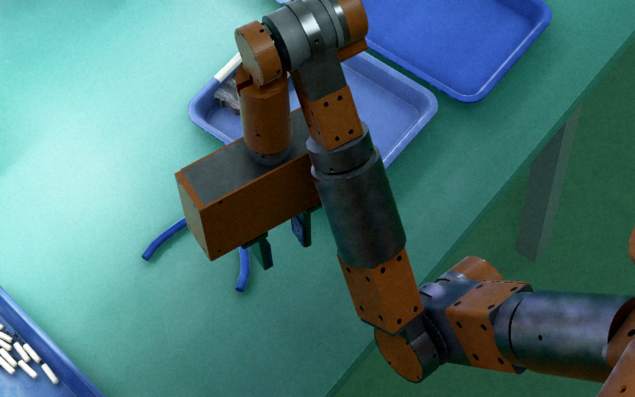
In camera coordinates, the point at (354, 284) has a depth of 1.09 meters.
In camera coordinates, the blue-handled pliers @ (159, 242) has a depth of 1.33 meters.
In camera coordinates, the blue tray @ (57, 357) has a depth of 1.25 meters.
